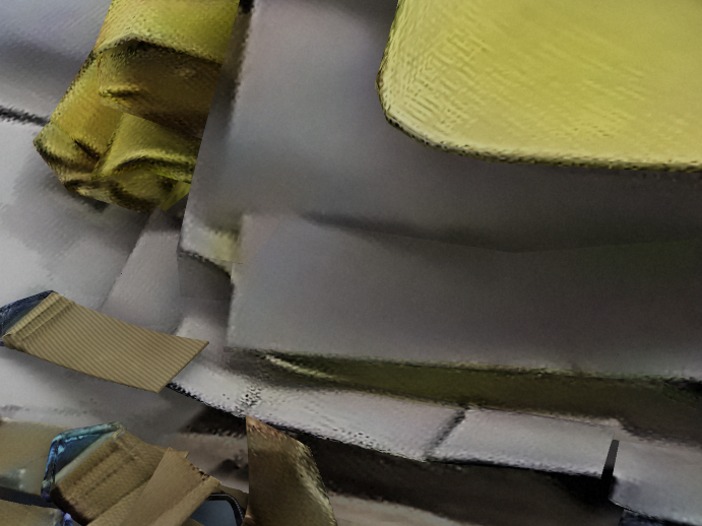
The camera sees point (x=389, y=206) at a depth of 63.4 centimeters.
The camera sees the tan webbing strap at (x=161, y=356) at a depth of 62.1 centimeters.
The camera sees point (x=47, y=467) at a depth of 57.7 centimeters.
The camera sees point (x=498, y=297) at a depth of 60.0 centimeters.
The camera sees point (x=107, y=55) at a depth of 73.4 centimeters.
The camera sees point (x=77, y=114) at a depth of 77.1 centimeters.
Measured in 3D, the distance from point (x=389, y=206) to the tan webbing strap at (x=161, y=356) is 13.0 centimeters.
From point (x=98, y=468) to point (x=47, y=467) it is 2.4 centimeters.
